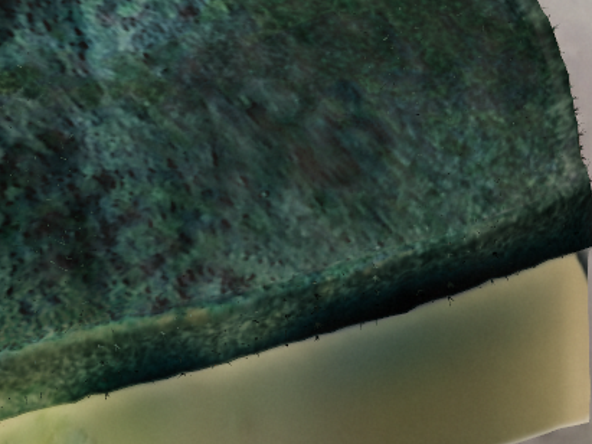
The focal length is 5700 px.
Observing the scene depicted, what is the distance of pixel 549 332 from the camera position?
53.8cm

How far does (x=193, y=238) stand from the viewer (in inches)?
20.67

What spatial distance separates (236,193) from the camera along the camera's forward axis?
0.529m

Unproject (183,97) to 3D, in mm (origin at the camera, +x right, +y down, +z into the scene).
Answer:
(-11, -12, 538)

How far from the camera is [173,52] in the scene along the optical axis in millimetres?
543

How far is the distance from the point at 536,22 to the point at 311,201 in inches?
1.20

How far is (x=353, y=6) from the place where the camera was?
0.545m

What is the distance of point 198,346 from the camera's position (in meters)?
0.521

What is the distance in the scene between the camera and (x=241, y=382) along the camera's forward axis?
0.527 m

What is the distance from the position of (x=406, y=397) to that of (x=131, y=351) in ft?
0.103

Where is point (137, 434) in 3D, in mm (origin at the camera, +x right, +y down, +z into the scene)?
(-15, 20, 528)

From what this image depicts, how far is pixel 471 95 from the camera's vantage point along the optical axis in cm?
53.6

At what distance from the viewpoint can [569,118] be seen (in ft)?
1.747

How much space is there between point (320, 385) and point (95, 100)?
35 millimetres

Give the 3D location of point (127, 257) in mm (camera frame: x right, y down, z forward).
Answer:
(-15, 3, 524)
